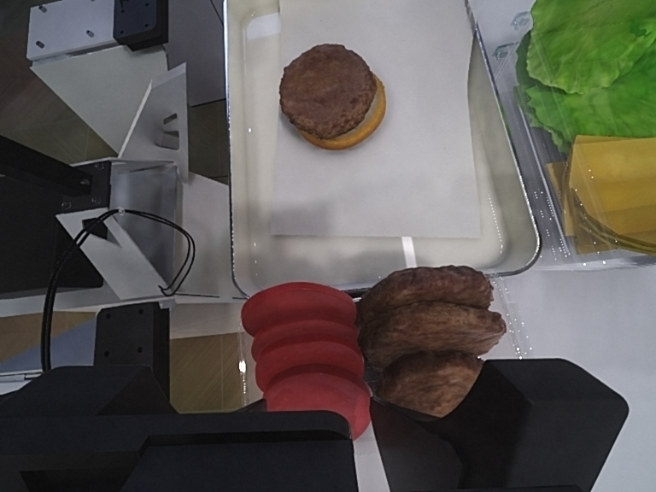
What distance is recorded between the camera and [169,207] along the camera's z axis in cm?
50.7

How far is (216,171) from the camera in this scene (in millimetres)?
1220

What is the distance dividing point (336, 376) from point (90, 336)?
0.414 meters

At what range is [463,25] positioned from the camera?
0.225 metres

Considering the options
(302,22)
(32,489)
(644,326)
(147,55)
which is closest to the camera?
(32,489)

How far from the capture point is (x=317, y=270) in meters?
0.222

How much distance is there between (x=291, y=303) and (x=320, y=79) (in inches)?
8.14

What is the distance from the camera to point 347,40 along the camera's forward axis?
0.854ft

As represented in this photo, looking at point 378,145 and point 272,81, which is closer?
point 378,145

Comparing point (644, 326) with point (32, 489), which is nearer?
point (32, 489)

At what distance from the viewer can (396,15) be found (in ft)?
0.814

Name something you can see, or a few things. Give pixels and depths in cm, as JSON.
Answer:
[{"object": "clear box", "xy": [556, 216], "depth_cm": 16.3}, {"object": "brown patty", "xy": [377, 336], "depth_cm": 14.6}, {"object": "red tomato slice", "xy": [345, 353], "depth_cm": 16.3}]

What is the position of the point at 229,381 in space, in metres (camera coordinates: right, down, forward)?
(-0.436, 0.599, 1.014)

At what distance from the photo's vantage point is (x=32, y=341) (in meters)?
1.162

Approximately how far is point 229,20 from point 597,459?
40.9 centimetres

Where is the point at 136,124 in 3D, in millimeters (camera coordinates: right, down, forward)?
(-374, -237, 447)

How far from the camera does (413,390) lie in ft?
0.487

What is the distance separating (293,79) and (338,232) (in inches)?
6.00
